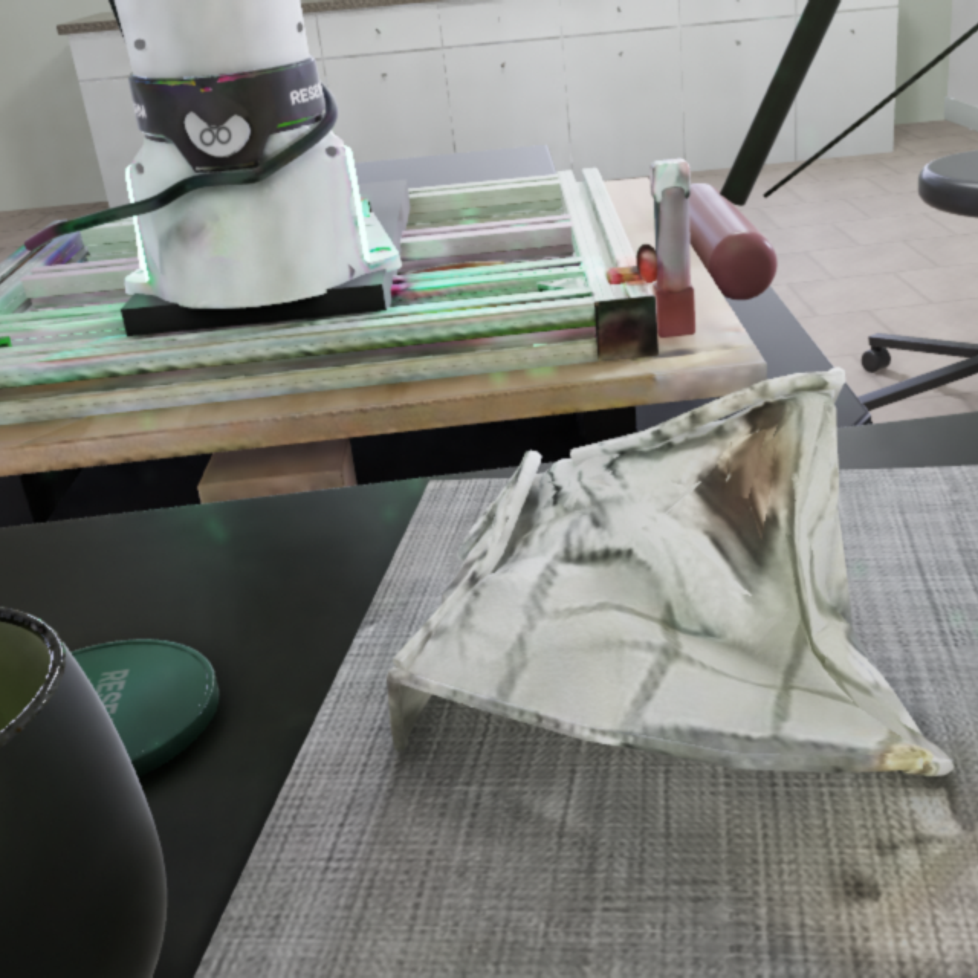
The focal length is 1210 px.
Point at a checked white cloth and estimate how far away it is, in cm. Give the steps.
Location: (615, 627)
Endpoints: (389, 710), (848, 579)
Span in pixels = √((848 − 389)² + (710 − 579)²) = 477 px
Real span ≈ 15.8 cm
Distance = focal length × real span / span in pixels = 1210 × 15.8 / 477 = 40.1 cm
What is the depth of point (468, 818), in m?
0.378
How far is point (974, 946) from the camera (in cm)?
31.8
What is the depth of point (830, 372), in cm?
40.3
